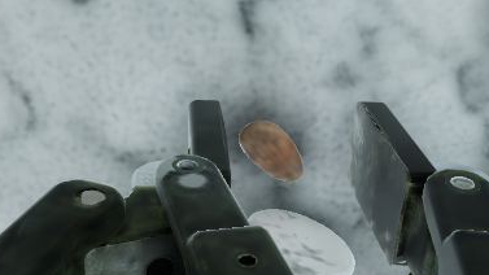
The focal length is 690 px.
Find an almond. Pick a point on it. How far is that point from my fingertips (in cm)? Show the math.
Where the fingertips would meet: pixel (281, 136), depth ~ 17.0 cm
Almond: pixel (266, 153), depth ~ 17.2 cm
Ahead = object depth - fingertip depth = 17.2 - 17.0 = 0.2 cm
Right of the fingertips ~ -0.4 cm
Down from the fingertips ~ 0.4 cm
Straight-line distance = sqrt(ahead**2 + right**2 + down**2) = sqrt(0.2**2 + (-0.4)**2 + 0.4**2) = 0.6 cm
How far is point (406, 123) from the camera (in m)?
0.18
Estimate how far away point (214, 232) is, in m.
0.10
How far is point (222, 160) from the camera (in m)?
0.14
